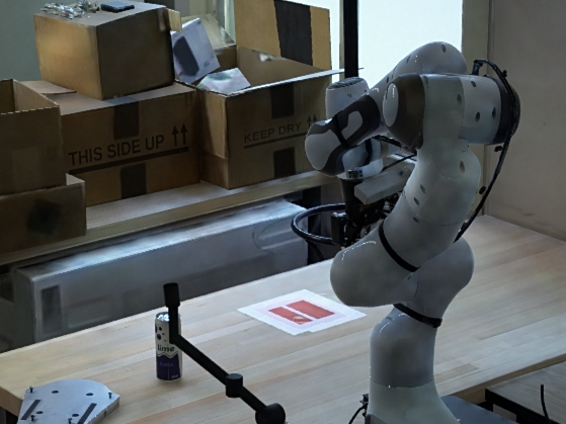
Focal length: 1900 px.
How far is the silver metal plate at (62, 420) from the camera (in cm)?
358.4
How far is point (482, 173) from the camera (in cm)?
471.5
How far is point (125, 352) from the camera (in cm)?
392.1
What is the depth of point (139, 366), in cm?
384.9
